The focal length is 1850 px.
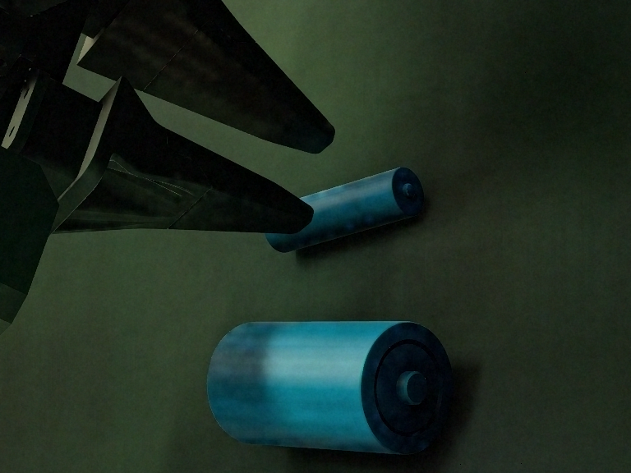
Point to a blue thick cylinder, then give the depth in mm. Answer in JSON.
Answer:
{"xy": [295, 403], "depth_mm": 459}

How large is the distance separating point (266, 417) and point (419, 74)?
13.4 centimetres

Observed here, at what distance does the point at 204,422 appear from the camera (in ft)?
1.737

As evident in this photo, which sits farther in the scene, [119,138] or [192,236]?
[192,236]

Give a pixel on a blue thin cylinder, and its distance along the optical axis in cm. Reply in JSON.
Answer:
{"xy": [339, 217], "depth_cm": 52.1}

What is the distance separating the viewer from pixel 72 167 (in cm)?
45.7

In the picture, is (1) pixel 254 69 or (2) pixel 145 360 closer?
(1) pixel 254 69

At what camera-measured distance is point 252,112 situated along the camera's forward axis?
0.521 meters

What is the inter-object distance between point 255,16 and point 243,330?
0.600 feet

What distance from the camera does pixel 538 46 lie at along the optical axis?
523 millimetres

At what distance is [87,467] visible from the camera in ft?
1.824

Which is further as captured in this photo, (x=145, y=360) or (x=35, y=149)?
(x=145, y=360)

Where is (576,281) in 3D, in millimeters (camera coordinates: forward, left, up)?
(459, -65, -11)

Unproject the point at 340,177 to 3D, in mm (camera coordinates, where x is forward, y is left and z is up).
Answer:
(552, -7, 17)

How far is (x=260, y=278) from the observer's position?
0.551 m

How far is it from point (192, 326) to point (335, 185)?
0.061 meters

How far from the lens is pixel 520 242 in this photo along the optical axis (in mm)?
481

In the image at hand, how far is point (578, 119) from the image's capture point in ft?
1.619

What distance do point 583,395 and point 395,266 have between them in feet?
0.295
